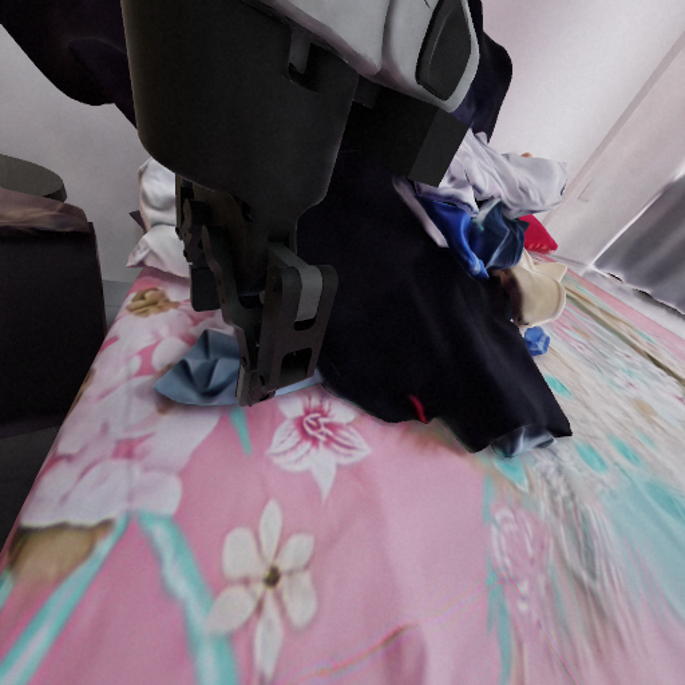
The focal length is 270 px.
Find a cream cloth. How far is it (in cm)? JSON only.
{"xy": [543, 297], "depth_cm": 34.8}
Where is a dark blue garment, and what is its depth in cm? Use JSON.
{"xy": [506, 249], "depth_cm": 33.0}
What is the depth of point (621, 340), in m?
0.57
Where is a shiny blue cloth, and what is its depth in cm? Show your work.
Location: (454, 225)
Opposite edges: (439, 202), (487, 280)
Span in the image = √((487 - 439)² + (280 - 202)²) = 92 px
Actual span ≈ 10.3 cm
Distance = focal length × actual span / span in the image = 270 × 10.3 / 92 = 30.2 cm
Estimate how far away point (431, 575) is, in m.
0.16
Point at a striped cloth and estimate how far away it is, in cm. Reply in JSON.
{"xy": [24, 220], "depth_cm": 39.6}
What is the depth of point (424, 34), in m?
0.09
